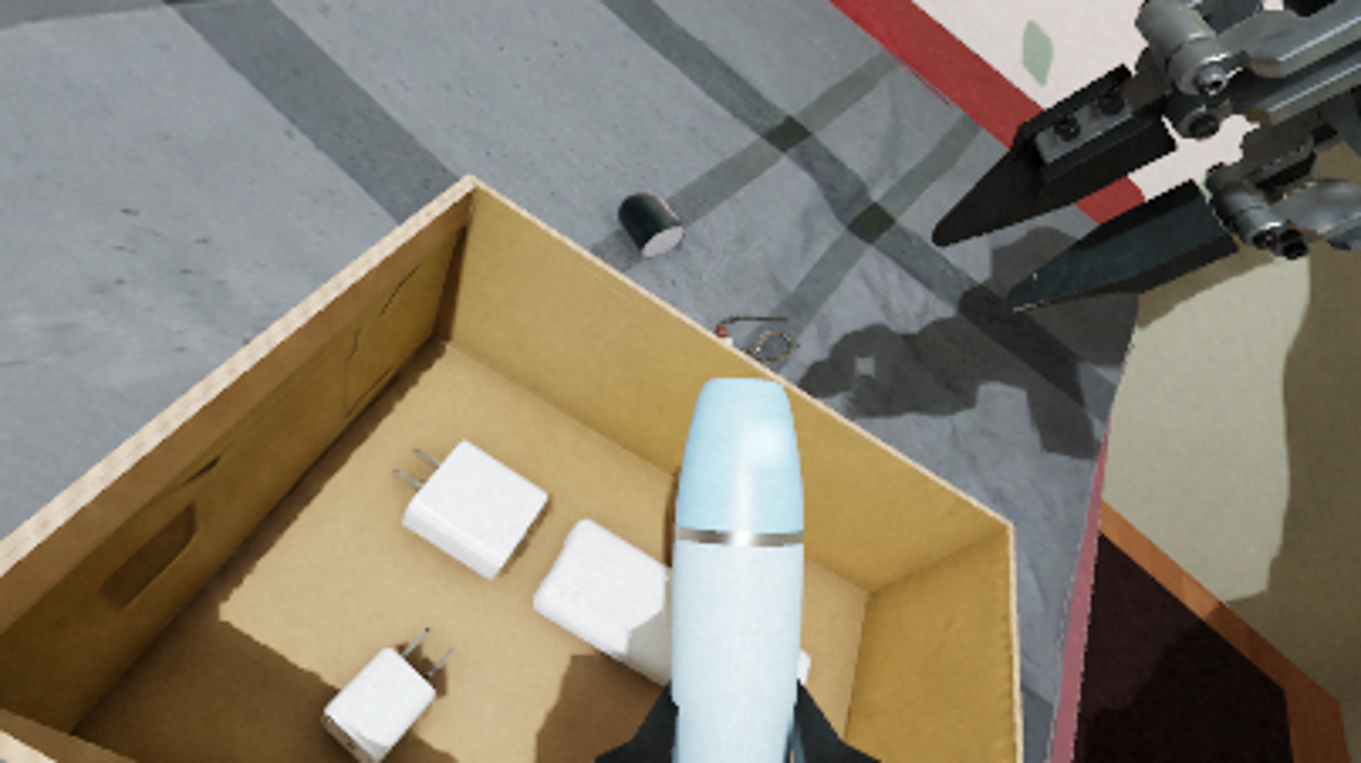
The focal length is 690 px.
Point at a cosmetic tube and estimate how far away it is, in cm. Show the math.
Position in the image: (731, 751)
Endpoints: (672, 634), (799, 634)
Size in the image = 799 − 672 = 127 px
Physical size ≈ 2.4 cm
Distance from the camera = focal length × physical size ÷ size in the image = 690 × 2.4 ÷ 127 = 13.0 cm
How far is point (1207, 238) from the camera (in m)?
0.184
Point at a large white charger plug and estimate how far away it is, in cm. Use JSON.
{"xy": [467, 487], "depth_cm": 30.5}
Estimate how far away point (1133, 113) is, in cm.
15.3
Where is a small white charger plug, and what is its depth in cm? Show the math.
Position in the image: (396, 690)
Endpoints: (365, 665), (418, 718)
Size in the image = √((418 − 365)² + (718 − 665)²) = 75 px
Physical size ≈ 2.8 cm
Distance from the camera = focal length × physical size ÷ size in the image = 690 × 2.8 ÷ 75 = 25.8 cm
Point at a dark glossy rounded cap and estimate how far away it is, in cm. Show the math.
Position in the image: (646, 224)
Endpoints: (629, 196), (669, 249)
Size in the image = √((669 − 629)² + (249 − 196)²) = 66 px
Physical size ≈ 4.6 cm
Distance from the camera = focal length × physical size ÷ size in the image = 690 × 4.6 ÷ 66 = 48.1 cm
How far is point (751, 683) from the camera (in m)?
0.124
